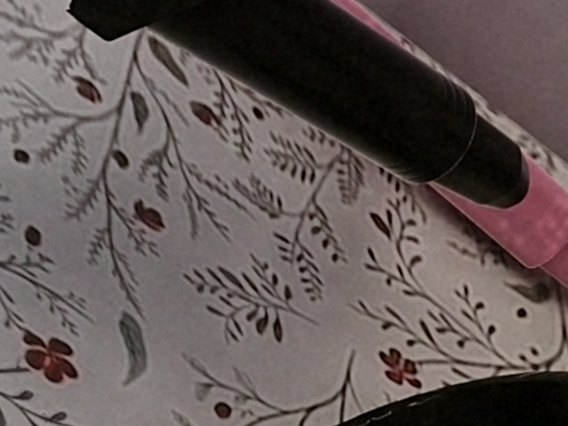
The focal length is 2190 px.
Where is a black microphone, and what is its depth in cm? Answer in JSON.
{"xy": [380, 94], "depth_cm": 61.5}
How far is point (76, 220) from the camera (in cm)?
68.5
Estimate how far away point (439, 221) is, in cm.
83.8
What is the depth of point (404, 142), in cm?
62.7
